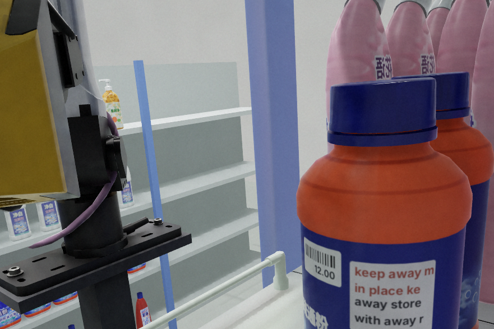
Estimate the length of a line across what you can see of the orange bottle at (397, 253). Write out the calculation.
Real span ≈ 6.4 cm
Edge pixels: (301, 253), (464, 253)
Apparent span = 464 - 301 = 163 px
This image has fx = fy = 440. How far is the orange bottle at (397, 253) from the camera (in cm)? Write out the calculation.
Distance from the camera = focal length * real span / apparent span = 440 * 6.4 / 163 = 17.3 cm
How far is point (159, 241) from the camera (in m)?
0.511
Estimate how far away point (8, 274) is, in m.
0.425
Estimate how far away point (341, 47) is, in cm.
34.6
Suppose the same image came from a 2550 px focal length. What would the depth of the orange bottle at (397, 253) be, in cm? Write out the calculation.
Distance from the camera = focal length * real span / apparent span = 2550 * 6.4 / 163 = 100.1 cm
